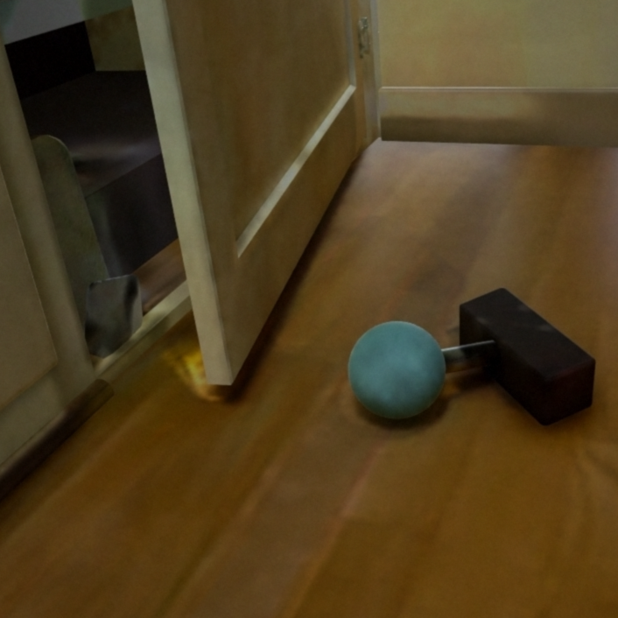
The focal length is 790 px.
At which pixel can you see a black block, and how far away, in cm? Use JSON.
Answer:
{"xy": [531, 361], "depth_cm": 48.5}

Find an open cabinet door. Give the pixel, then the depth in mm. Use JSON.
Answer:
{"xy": [234, 124], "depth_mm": 538}

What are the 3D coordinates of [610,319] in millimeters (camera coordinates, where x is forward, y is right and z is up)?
(584, 223, -7)

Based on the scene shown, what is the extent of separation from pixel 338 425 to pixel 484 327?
4.64 inches

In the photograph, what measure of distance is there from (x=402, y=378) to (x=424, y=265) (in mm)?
243

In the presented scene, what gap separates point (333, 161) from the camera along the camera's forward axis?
0.811 m

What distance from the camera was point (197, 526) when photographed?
438 millimetres

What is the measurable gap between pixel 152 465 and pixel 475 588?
21.1cm

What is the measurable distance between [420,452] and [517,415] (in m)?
0.070

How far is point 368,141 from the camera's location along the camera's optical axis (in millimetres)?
1009

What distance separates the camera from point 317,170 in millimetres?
746

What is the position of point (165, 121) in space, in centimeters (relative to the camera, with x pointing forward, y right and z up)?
(44.6, -8.1, 10.6)

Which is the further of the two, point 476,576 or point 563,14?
point 563,14

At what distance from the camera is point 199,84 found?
0.461 meters

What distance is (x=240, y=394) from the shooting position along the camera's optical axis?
54.8 centimetres

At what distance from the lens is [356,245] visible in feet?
2.448

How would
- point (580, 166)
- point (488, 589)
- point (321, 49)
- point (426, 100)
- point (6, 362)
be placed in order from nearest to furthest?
1. point (488, 589)
2. point (6, 362)
3. point (321, 49)
4. point (580, 166)
5. point (426, 100)

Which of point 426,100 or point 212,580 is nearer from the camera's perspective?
point 212,580

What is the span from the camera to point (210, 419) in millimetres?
525
